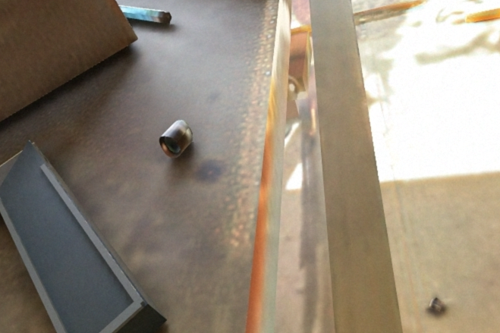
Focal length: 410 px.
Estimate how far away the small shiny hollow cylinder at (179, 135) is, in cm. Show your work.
True span ~ 1.5 cm
Opposite edges: (163, 152), (189, 126)
Span in the image = sqrt((189 - 163)**2 + (152 - 126)**2) = 37 px
Depth = focal length * true span / span in the image = 410 * 1.5 / 37 = 16.6 cm
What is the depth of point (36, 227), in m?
0.149
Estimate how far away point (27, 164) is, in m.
0.178
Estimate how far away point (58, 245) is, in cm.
14.0
